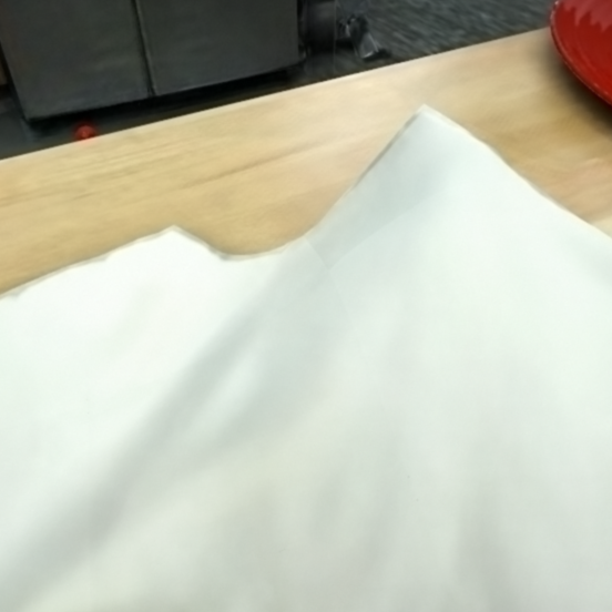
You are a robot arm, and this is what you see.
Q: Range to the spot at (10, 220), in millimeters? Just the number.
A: 316
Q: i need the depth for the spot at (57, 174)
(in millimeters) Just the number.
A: 340
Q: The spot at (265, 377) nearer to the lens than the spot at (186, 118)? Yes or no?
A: yes
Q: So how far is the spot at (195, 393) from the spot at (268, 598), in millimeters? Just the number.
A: 68
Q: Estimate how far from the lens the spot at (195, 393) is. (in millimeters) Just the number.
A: 218
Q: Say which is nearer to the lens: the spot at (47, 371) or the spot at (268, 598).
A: spot at (268, 598)
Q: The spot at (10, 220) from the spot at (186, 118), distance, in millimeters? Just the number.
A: 109
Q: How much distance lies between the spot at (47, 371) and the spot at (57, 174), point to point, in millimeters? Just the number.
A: 133
